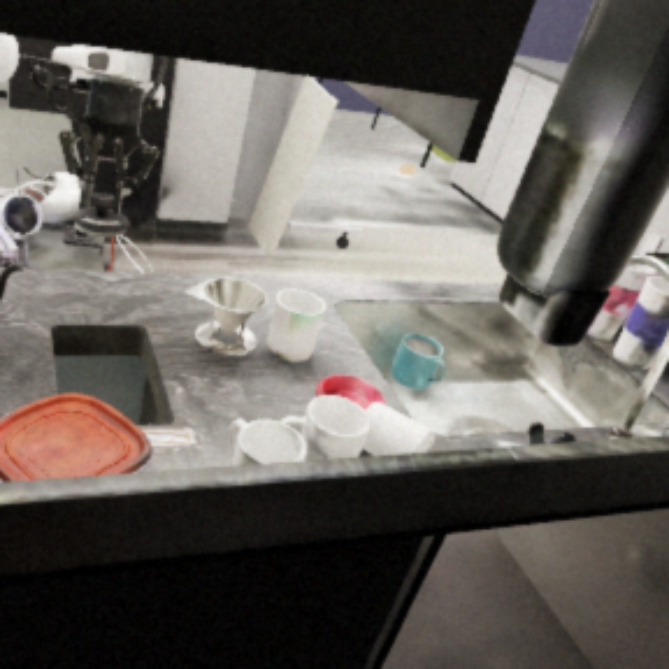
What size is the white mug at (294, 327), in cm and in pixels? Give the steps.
Physical span ≈ 11.8 cm
Edges: (287, 359), (304, 290)
Apparent span = √((304 - 287)² + (359 - 290)²) = 71 px
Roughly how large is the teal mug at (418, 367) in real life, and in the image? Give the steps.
Physical span ≈ 11.5 cm
Edges: (418, 334), (418, 389)
Apparent span = 389 - 334 = 55 px
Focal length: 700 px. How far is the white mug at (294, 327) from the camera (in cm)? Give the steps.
Distance = focal length × physical span / apparent span = 700 × 11.8 / 71 = 116.3 cm
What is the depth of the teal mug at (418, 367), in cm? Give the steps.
Distance = focal length × physical span / apparent span = 700 × 11.5 / 55 = 146.4 cm
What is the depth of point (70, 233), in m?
1.590
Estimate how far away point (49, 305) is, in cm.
111.5
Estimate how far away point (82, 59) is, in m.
0.873
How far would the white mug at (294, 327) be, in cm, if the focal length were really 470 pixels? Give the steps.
Distance = focal length × physical span / apparent span = 470 × 11.8 / 71 = 78.1 cm
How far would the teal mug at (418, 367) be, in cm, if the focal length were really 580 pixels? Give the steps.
Distance = focal length × physical span / apparent span = 580 × 11.5 / 55 = 121.3 cm
